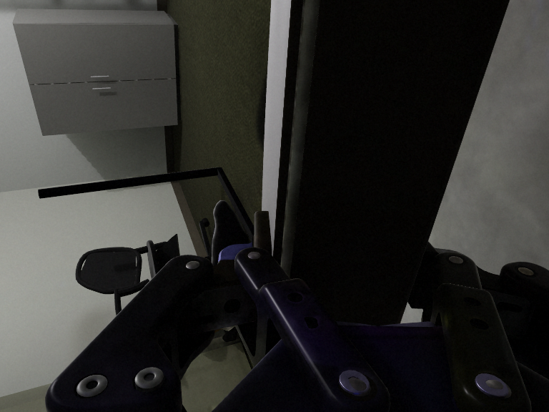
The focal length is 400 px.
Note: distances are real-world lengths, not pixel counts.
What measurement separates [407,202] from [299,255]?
0.04 m

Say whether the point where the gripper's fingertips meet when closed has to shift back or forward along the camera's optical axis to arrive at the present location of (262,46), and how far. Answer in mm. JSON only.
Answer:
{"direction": "forward", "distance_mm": 1586}

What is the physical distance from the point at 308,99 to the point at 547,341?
101mm

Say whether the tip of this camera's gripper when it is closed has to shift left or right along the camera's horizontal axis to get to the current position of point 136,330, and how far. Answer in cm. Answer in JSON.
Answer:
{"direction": "left", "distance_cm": 5.4}

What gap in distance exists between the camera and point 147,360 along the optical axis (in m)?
0.08

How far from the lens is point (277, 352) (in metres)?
0.09

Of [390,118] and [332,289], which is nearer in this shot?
[390,118]

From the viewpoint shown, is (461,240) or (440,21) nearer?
(440,21)

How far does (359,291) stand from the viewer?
0.14 metres

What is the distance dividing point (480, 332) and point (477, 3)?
72 mm

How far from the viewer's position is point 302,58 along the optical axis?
94mm

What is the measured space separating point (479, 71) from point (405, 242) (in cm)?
5.3

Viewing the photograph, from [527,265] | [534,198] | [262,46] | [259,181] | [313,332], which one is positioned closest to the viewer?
[313,332]

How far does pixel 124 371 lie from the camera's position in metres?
0.08

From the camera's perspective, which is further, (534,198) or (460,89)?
(534,198)

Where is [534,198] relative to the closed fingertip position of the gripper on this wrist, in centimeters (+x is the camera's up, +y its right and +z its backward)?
(1.5, 15.4, -10.4)

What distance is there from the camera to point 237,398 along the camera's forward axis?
0.08 metres

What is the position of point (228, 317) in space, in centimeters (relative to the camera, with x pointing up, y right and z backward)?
(-3.4, -1.4, -12.2)

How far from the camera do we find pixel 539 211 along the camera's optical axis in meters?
0.28

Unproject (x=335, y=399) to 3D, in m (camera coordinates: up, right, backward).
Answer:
(-0.034, 0.011, -0.070)

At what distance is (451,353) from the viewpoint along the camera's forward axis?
8.5 centimetres

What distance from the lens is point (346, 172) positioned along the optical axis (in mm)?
111

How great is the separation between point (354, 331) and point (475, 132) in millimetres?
269

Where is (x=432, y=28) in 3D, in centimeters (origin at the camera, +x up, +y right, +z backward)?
(4.0, 3.6, -9.2)

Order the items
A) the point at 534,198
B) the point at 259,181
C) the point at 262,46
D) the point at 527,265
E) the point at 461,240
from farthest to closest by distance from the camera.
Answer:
the point at 259,181 → the point at 262,46 → the point at 461,240 → the point at 534,198 → the point at 527,265

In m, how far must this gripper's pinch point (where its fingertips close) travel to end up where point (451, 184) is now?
0.21

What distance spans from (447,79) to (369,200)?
3.7cm
